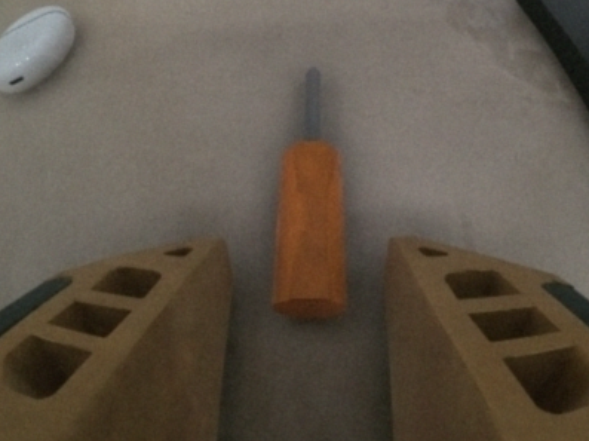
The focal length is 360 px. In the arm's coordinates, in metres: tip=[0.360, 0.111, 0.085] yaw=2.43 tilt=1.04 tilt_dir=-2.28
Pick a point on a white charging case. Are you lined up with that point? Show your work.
White charging case: at (40, 54)
Going straight down, the gripper lands at: (304, 265)
Offset right in the picture ≈ -0.115 m
Offset up in the picture ≈ 0.080 m
Picture right, in the arm's axes = (cos(yaw), sin(yaw)) = (cos(2.43), sin(2.43)) = (-0.757, 0.653)
Picture up, in the arm's axes = (-sin(yaw), cos(yaw)) = (-0.653, -0.757)
Move = offset right × picture right + offset up × picture up = -0.115 × (-0.757, 0.653) + 0.080 × (-0.653, -0.757) = (0.035, -0.136) m
New position = tip + move = (0.360, 0.111) + (0.035, -0.136) = (0.395, -0.025) m
Distance to move = √(0.035² + (-0.136)²) = 0.140 m
Lined up (within 0.02 m)? 0.140 ≥ 0.02, so no
